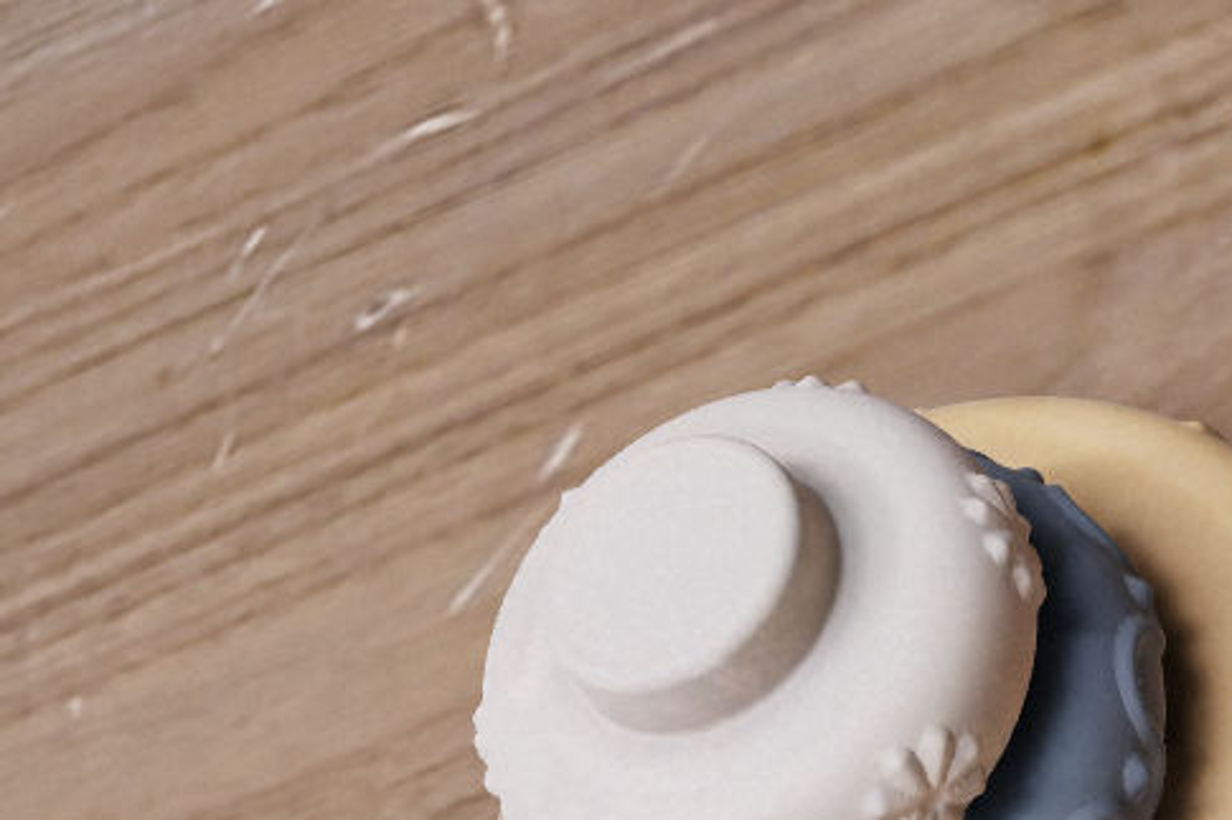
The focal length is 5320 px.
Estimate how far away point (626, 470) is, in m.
0.46
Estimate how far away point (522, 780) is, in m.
0.46
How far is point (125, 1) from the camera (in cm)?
62.9
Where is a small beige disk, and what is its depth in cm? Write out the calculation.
Position in the image: (684, 724)
Endpoints: (536, 542), (985, 784)
Apparent size = √((985 − 536)² + (784 − 542)²) = 510 px
Actual size ≈ 4.5 cm
Distance from the camera = focal length × actual size ÷ apparent size = 5320 × 4.5 ÷ 510 = 46.9 cm
